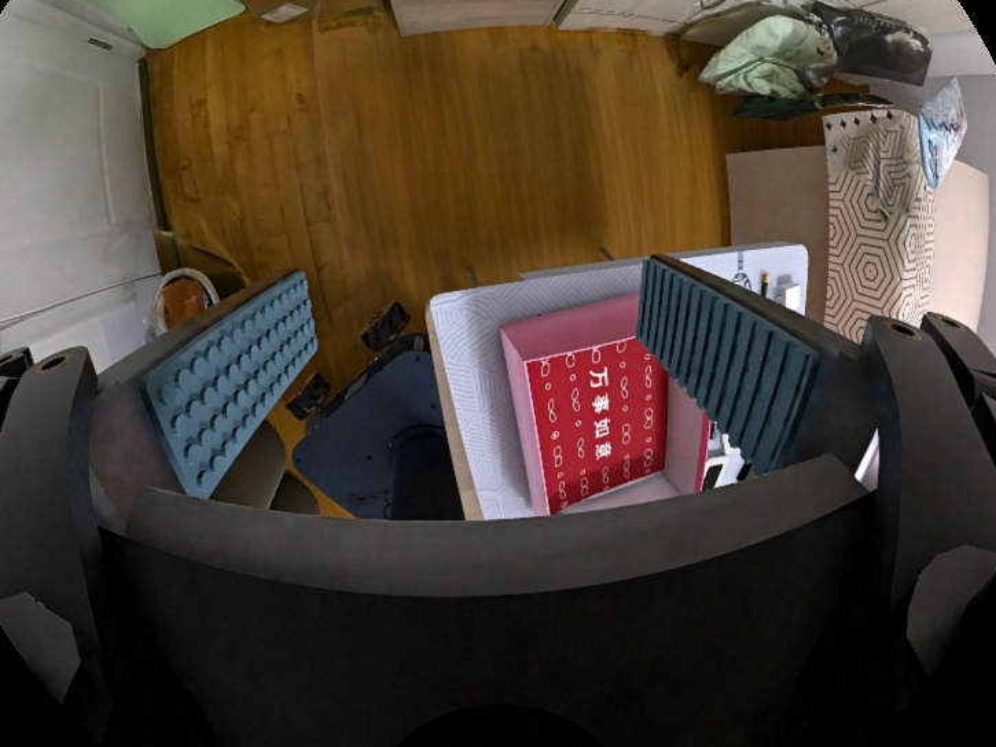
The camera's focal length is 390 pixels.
How far must the end effector travel sideways and vertically to aim directly at the pink box at pixel 522,341, in centimetres? Return JSON. Use signs: + is left and up.

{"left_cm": -4.6, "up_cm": -11.5}

Gripper needs to face the spot at 518,345. What's the shift across and up/down, in centimetres? Return JSON. Positive means left and up.

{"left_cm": -4.1, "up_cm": -11.6}

Determine the axial distance between the fingertips and the pink box at pixel 522,341. In centimetres, please. Return JSON.

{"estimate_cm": 22.8}

For alignment with the spot at 584,408, how should the TCP move across and up or down in its own frame, in centimetres? Return JSON. Count left and up as positive.

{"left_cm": -13.0, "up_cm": -22.3}

Is the spot at 698,442 beyond where the jaws end up after a 30 cm advance along their pointing direction? Return JSON.

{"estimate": false}

Estimate the sideways and vertical offset of the spot at 698,442 from the gripper's line of sight. In centimetres, please. Return JSON. Count left and up as positive.

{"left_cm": -26.2, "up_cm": -24.5}

Given the gripper's current pointing direction, how far ahead of the fingertips is the spot at 584,408, in centimetres? Return JSON.

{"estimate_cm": 27.2}

